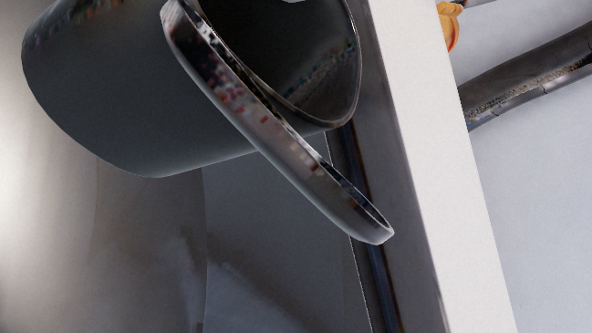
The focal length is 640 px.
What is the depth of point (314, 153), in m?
0.14
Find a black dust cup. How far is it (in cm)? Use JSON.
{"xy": [221, 12], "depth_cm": 18.9}
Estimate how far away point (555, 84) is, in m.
0.50
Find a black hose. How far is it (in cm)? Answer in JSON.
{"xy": [590, 42], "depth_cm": 47.6}
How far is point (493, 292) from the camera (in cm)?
35.9
